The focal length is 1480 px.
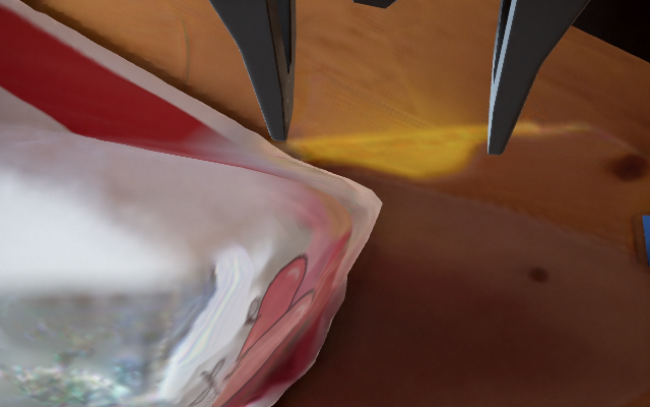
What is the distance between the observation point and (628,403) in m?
0.52

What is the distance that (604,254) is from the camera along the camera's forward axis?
0.54 m

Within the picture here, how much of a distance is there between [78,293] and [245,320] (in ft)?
0.16

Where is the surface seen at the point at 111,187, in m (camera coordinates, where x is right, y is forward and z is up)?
(-0.056, 0.389, 0.004)

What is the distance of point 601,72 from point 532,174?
0.157 feet

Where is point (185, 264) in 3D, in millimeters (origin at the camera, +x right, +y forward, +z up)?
(-35, 377, -15)

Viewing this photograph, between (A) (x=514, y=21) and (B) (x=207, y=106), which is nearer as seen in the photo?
(A) (x=514, y=21)

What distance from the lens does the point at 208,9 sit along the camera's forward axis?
57.0 cm

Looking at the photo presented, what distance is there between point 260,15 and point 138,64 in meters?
0.27

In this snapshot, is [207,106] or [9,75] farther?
[207,106]

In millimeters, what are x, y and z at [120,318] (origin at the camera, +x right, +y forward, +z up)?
(-53, 382, -30)

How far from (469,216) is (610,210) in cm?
5.1

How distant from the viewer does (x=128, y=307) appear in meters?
0.38

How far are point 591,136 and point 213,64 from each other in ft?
0.47

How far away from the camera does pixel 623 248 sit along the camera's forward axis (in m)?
0.54

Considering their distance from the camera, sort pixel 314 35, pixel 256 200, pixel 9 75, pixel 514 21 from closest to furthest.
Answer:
1. pixel 514 21
2. pixel 256 200
3. pixel 9 75
4. pixel 314 35

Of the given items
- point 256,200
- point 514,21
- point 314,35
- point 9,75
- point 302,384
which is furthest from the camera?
point 314,35

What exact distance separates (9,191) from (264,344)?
11.0 cm

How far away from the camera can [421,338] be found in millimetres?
533

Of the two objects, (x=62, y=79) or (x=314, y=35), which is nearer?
(x=62, y=79)

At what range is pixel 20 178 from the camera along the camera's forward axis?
38.3cm

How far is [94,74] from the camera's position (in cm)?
52.8

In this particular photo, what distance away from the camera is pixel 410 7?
56.7cm
